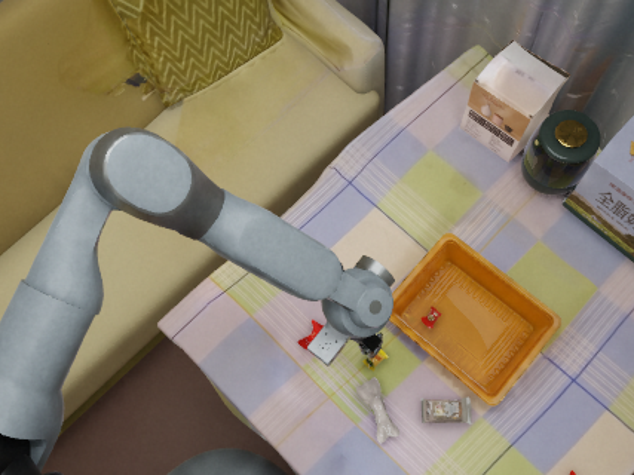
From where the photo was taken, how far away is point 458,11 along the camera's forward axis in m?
1.590

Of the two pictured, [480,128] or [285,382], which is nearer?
[285,382]

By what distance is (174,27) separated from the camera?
171.7cm

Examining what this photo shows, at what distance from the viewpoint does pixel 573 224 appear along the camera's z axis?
136.9cm

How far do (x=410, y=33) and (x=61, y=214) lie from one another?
4.072 ft

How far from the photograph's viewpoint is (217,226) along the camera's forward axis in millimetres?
819

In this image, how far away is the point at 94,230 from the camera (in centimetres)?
77.3

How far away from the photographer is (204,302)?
135.1cm

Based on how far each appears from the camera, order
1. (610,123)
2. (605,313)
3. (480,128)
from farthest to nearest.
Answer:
(610,123), (480,128), (605,313)

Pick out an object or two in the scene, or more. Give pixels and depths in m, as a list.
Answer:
- white snack pack [380,416]: 1.240 m
- orange plastic tray [486,333]: 1.302 m
- grey snack packet [432,405]: 1.243 m
- milk carton box [622,193]: 1.212 m
- dark green cylinder [557,181]: 1.315 m

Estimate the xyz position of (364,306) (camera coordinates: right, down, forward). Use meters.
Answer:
(0.062, 0.090, 0.911)

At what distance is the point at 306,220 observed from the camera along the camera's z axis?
1400mm

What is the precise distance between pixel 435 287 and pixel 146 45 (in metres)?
0.960

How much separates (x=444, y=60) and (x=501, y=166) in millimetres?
469

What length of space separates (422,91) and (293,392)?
682 mm

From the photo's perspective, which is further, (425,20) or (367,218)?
(425,20)

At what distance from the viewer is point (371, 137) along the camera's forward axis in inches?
57.16

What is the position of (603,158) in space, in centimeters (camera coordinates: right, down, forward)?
(49.1, -13.6, 120.7)
